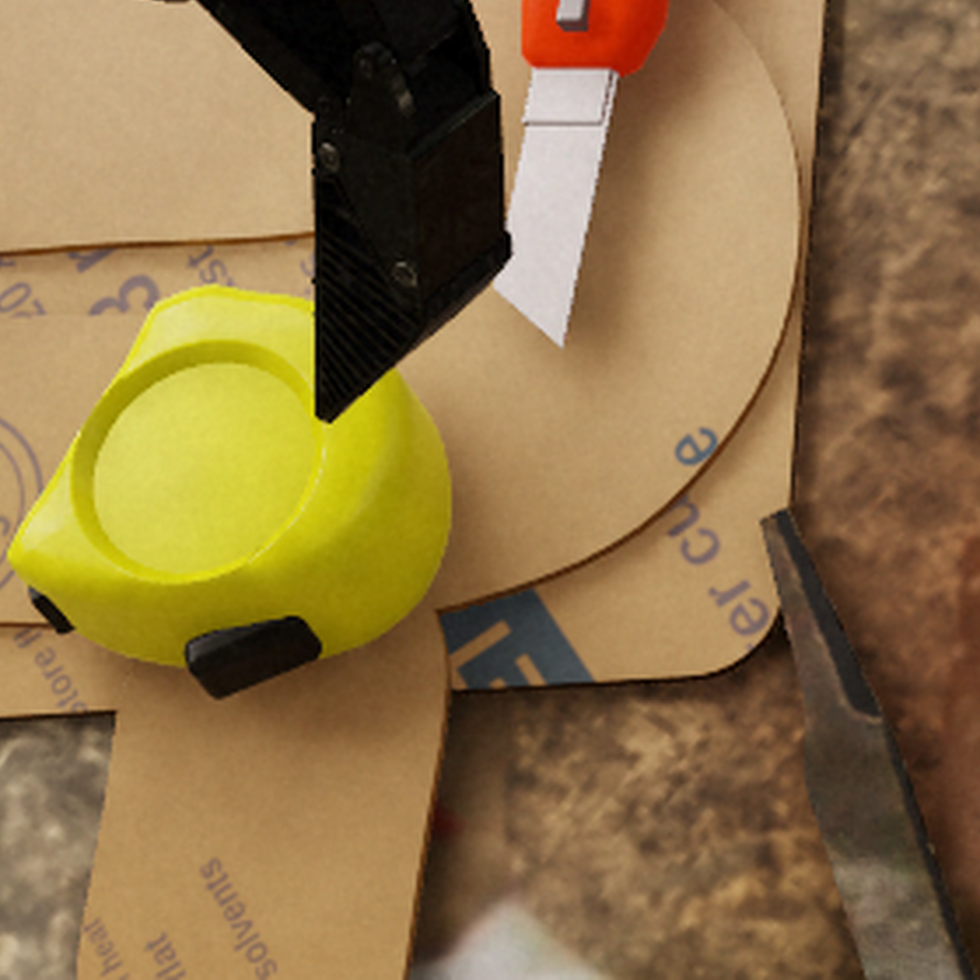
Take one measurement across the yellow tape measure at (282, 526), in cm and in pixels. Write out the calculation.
Actual size ~ 7.8 cm
Edge pixels: (91, 410), (412, 605)
Apparent size = sqrt((412 - 91)**2 + (605 - 410)**2) = 376 px
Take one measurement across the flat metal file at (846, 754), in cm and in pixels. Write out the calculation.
Actual size ~ 1.9 cm
Edge pixels: (805, 768), (895, 738)
Apparent size = sqrt((895 - 805)**2 + (768 - 738)**2) = 95 px
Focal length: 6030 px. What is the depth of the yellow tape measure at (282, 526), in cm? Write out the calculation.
Depth = focal length * actual size / apparent size = 6030 * 7.8 / 376 = 125.1 cm
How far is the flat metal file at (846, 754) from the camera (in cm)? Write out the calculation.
Depth = focal length * actual size / apparent size = 6030 * 1.9 / 95 = 120.6 cm
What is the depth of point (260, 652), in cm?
121.8
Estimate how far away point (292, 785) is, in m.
1.225
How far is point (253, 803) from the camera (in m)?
1.226
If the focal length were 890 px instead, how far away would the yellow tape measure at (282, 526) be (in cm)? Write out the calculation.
Depth = focal length * actual size / apparent size = 890 * 7.8 / 376 = 18.5 cm
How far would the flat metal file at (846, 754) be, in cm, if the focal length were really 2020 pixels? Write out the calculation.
Depth = focal length * actual size / apparent size = 2020 * 1.9 / 95 = 40.4 cm
